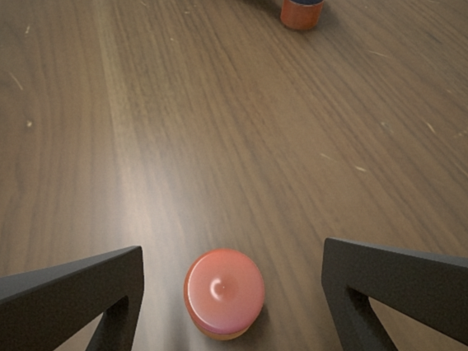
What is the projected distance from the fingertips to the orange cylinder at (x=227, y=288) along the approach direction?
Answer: about 0.9 cm
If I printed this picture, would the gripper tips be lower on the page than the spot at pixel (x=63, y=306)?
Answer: no
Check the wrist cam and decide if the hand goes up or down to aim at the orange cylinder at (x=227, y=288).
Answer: down
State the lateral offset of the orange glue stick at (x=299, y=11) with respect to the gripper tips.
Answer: 5.1 cm right
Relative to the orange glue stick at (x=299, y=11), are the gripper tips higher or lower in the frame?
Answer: lower
